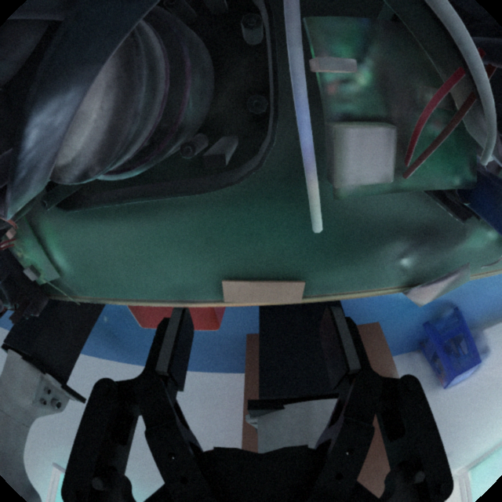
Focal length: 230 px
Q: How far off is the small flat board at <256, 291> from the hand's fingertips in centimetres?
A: 1.9
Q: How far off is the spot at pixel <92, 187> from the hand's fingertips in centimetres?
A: 11.0
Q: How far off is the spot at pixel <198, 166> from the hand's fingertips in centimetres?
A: 7.8
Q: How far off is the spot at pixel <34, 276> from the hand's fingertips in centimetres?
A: 17.2
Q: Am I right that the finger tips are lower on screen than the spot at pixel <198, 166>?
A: yes
